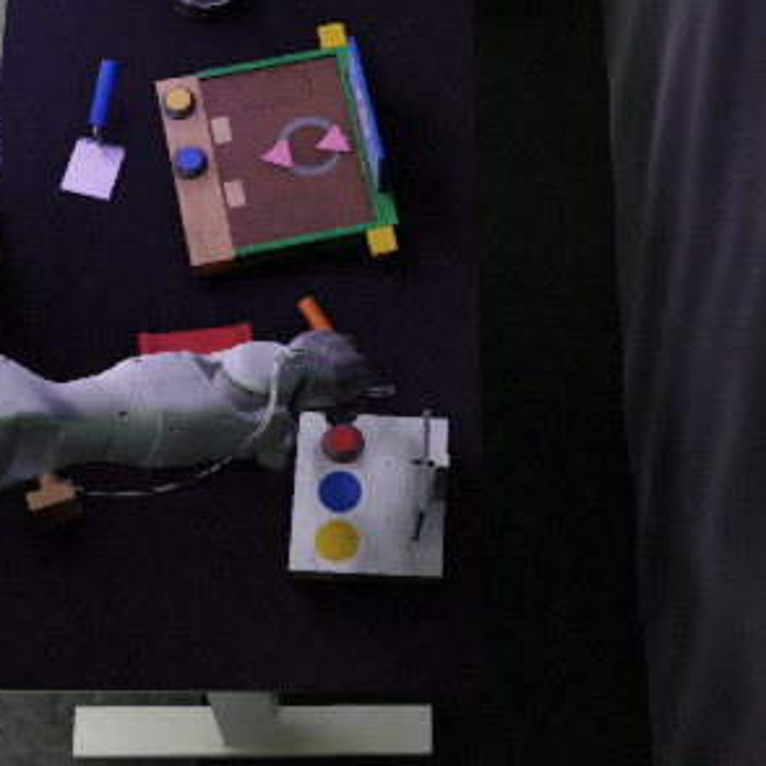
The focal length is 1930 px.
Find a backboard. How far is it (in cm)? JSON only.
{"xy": [355, 82], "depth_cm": 237.7}
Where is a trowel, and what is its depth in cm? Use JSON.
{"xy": [84, 168], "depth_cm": 242.7}
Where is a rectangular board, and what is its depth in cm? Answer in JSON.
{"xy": [319, 220], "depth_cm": 236.9}
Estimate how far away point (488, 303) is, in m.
3.172
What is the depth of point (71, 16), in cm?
251.9
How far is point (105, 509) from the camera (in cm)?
224.8
